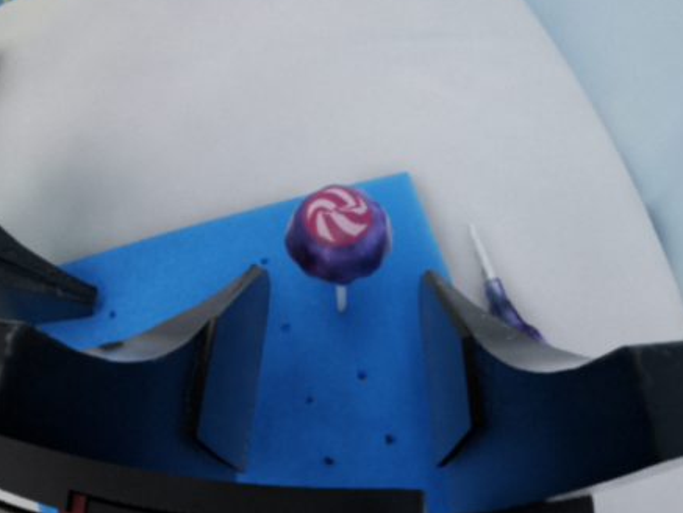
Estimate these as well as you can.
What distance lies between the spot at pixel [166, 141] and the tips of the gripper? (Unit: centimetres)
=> ~14 cm
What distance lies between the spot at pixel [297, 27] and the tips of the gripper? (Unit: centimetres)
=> ~19 cm
